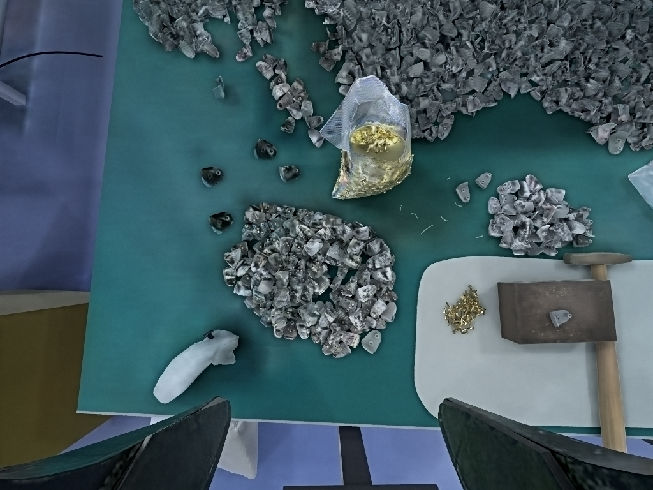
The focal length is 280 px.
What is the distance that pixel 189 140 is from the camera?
436 millimetres

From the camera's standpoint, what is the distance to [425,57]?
1.402ft

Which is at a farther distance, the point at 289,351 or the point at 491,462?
the point at 289,351

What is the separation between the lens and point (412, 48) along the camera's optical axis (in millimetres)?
430

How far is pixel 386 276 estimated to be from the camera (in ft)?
1.281

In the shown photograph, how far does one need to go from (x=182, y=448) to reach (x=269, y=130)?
0.427 m

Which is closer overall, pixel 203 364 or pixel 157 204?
pixel 203 364

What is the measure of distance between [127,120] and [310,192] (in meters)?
0.307

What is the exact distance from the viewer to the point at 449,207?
1.383ft

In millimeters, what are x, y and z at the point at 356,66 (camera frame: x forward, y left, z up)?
(431, -46, 270)

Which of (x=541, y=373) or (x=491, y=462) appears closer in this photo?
(x=491, y=462)

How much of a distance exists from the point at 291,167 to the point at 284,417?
1.178ft

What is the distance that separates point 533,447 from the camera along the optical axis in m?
0.064

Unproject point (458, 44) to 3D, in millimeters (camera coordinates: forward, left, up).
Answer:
(427, -198, 301)

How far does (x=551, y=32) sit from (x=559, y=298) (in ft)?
1.306

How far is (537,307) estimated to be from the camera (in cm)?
36.7

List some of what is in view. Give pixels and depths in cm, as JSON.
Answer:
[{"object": "hammer", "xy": [613, 422], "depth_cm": 37.2}, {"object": "dark brown block", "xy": [537, 325], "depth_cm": 36.5}]

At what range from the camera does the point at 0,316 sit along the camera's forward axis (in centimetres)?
63.9
